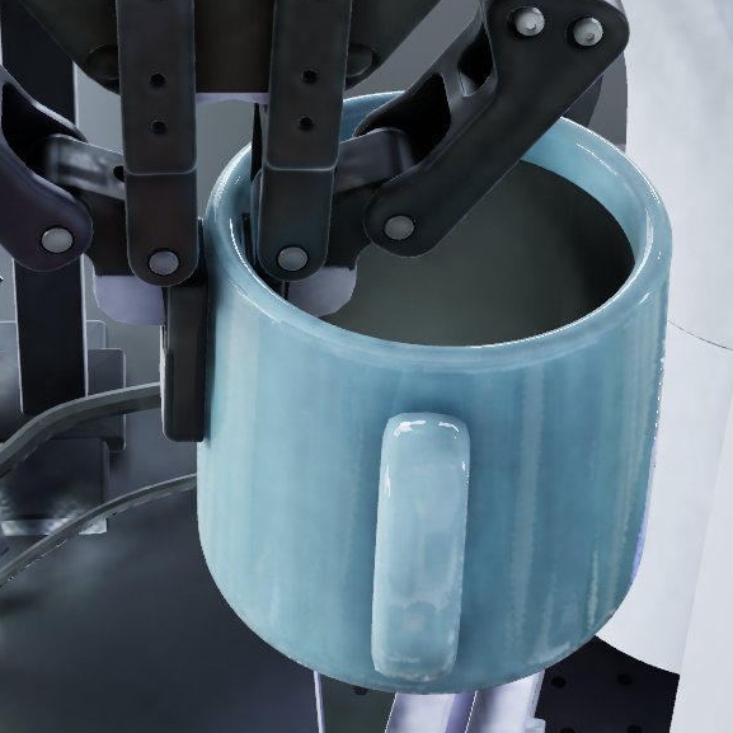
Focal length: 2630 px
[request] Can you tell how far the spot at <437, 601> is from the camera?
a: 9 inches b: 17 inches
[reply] b
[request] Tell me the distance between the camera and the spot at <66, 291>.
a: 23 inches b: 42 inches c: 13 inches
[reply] b
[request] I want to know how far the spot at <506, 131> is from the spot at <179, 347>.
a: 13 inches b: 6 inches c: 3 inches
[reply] c
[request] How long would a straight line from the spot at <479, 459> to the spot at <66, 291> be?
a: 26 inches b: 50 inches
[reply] a
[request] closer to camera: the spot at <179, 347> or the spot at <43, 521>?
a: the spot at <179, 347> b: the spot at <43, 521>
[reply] a
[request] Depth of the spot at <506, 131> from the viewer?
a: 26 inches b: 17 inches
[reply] b
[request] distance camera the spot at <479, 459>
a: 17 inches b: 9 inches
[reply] a
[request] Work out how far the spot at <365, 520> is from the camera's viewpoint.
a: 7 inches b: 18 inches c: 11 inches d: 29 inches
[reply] b
